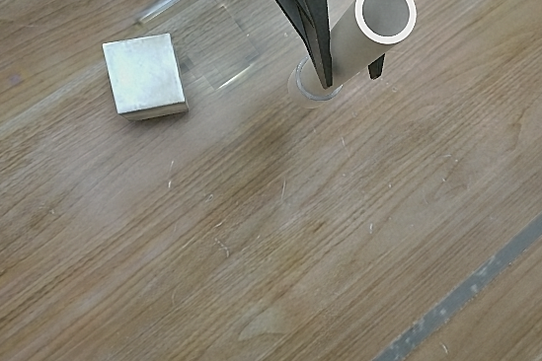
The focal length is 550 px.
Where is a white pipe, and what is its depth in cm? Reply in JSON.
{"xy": [366, 42], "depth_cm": 23.3}
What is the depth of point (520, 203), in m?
0.534
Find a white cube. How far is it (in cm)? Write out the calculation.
Location: (139, 66)
Edge pixels: (136, 38), (154, 117)
Size in pixels = √((154 − 136)² + (117 − 38)²) = 81 px
Physical size ≈ 6.7 cm
Depth = focal length × physical size / size in pixels = 550 × 6.7 / 81 = 45.5 cm
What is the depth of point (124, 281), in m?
0.457
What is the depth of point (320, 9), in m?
0.262
